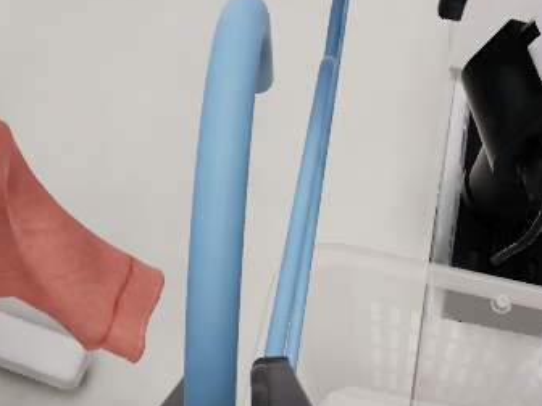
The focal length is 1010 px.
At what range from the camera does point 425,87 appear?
2.460 feet

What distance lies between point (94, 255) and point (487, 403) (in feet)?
1.059

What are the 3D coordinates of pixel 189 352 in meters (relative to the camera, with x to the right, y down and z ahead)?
(-0.006, 0.011, 0.072)

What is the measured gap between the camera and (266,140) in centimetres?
71.7

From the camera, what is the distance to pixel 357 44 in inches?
30.15

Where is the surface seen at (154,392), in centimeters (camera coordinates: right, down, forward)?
(-7.1, 11.6, 62.1)

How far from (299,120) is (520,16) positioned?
19.6cm

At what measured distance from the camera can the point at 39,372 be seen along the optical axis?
1.983 ft

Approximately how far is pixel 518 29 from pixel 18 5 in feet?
1.246

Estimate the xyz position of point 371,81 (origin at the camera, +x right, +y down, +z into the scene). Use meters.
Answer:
(0.075, -0.090, 0.750)

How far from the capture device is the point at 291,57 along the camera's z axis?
2.479 feet

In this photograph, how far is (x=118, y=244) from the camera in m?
0.670

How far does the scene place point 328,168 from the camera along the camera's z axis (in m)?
0.709

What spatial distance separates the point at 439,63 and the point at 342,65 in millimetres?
74

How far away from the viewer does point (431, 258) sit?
0.687m

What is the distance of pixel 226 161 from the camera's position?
0.072 m
